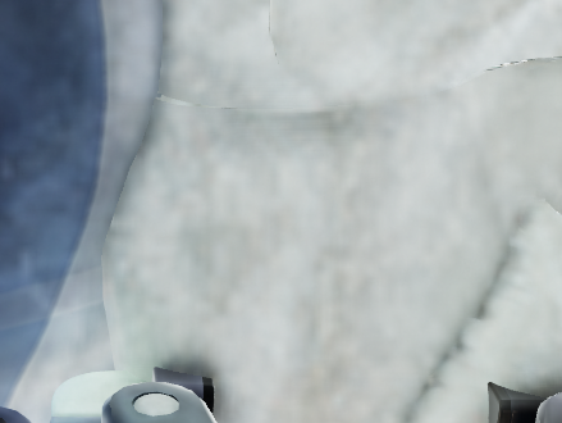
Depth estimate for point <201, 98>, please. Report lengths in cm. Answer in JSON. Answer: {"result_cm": 13.1}
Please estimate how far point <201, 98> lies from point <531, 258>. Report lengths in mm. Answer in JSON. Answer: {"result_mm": 47}
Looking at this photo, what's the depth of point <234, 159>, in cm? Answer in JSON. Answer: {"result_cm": 12.9}
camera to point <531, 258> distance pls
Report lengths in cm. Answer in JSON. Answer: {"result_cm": 14.8}
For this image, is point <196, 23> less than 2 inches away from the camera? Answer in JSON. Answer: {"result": false}
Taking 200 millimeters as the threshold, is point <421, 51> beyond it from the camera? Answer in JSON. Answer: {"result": false}
